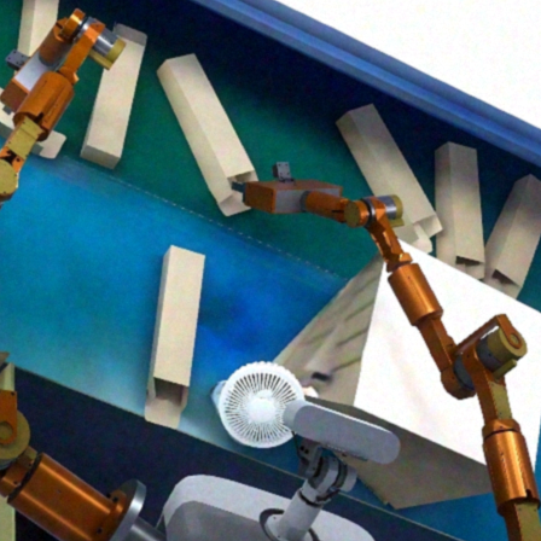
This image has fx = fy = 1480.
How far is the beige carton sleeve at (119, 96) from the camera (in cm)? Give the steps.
Actual span ≈ 6.8 cm
Opposite edges: (98, 91), (132, 100)
Apparent span = √((132 - 98)² + (100 - 91)²) = 35 px
Distance = focal length × actual span / apparent span = 1480 × 6.8 / 35 = 287.5 cm
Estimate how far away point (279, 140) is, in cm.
289.1
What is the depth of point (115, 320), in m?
2.574
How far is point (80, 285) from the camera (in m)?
2.574
